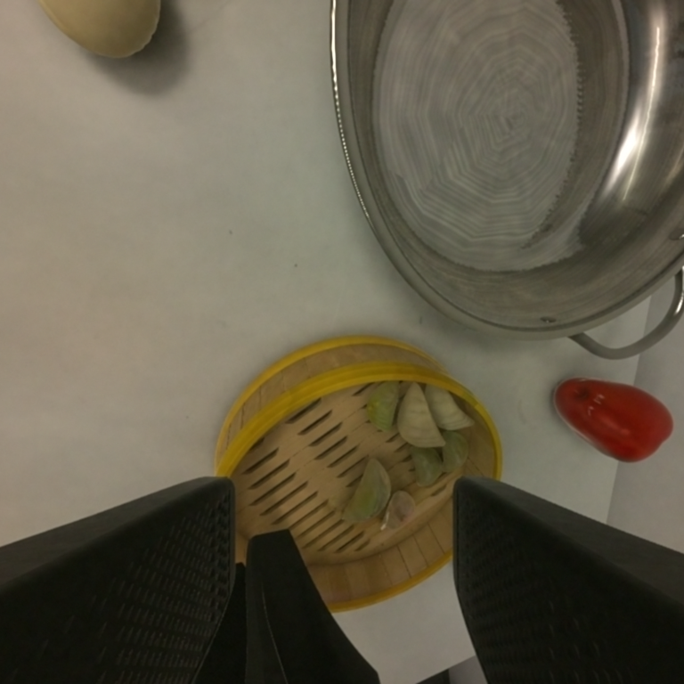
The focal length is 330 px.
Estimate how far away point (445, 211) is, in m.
0.24
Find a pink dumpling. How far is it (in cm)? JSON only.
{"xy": [400, 512], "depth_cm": 26.9}
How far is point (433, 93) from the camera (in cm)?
21.0
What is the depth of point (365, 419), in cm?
25.4
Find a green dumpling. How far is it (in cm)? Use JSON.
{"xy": [378, 412], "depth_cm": 23.5}
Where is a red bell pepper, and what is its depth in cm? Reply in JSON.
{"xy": [639, 430], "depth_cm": 28.0}
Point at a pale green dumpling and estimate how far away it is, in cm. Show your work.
Pixel: (362, 510)
Opposite edges: (358, 521), (384, 468)
Span in the image = √((384 − 358)² + (521 − 468)²) = 59 px
Actual span ≈ 4.7 cm
Depth = focal length × actual span ÷ span in the image = 330 × 4.7 ÷ 59 = 26.3 cm
